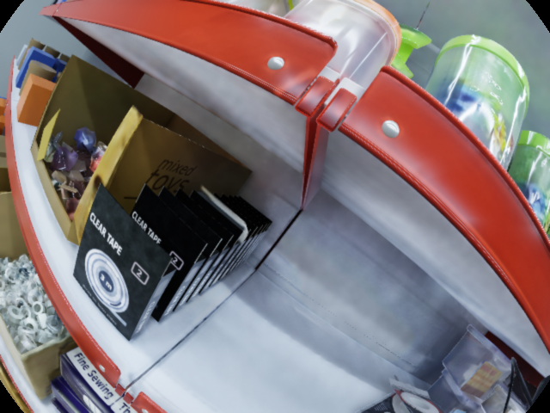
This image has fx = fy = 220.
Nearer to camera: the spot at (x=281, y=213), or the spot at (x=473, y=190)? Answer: the spot at (x=473, y=190)
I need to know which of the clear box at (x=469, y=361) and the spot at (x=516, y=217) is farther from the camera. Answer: the clear box at (x=469, y=361)
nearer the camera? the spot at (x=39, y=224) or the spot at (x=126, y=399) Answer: the spot at (x=126, y=399)
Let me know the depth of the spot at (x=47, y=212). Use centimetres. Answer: 23.4 centimeters
